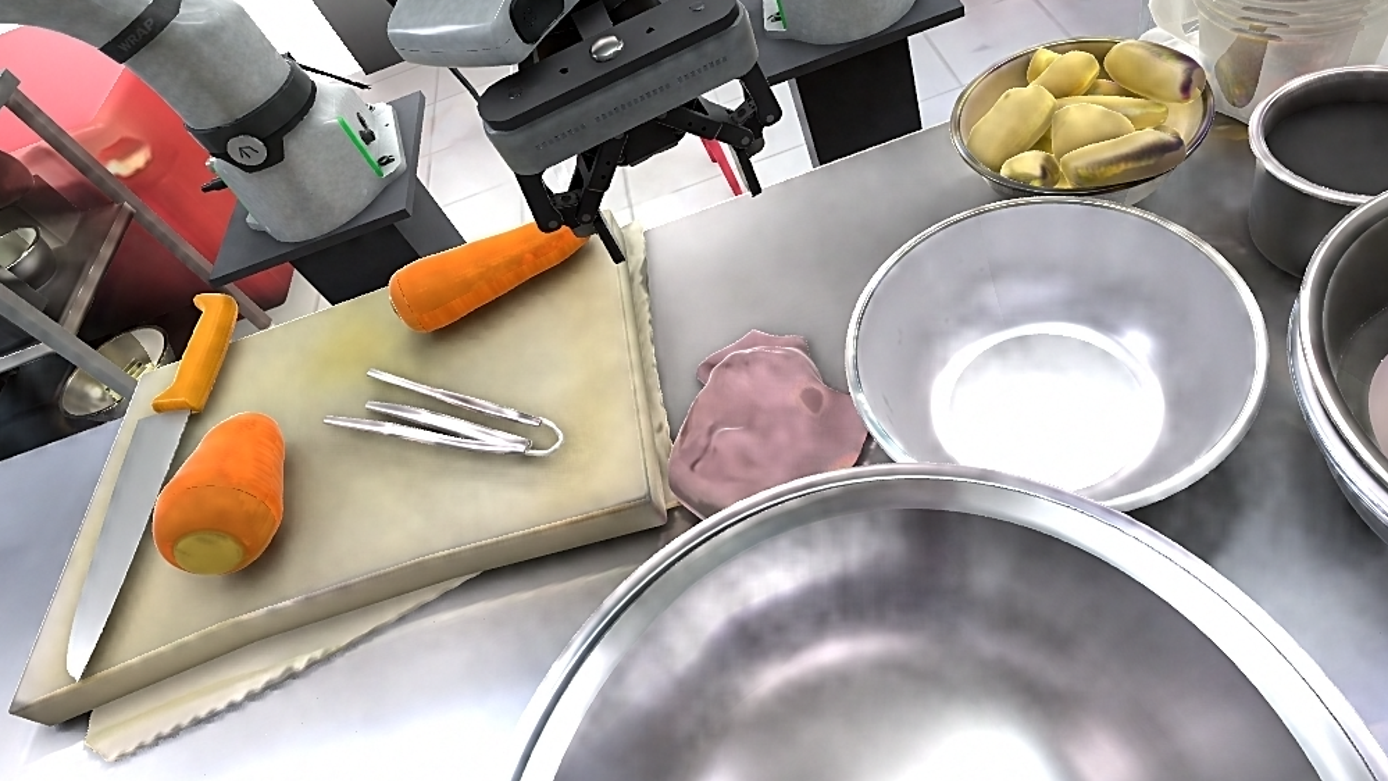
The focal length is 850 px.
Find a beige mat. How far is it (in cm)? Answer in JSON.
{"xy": [235, 685], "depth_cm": 57.1}
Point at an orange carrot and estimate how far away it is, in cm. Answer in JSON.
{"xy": [506, 256], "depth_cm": 67.5}
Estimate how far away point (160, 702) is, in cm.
57.9
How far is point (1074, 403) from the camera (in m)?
0.541
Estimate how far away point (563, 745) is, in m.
0.373
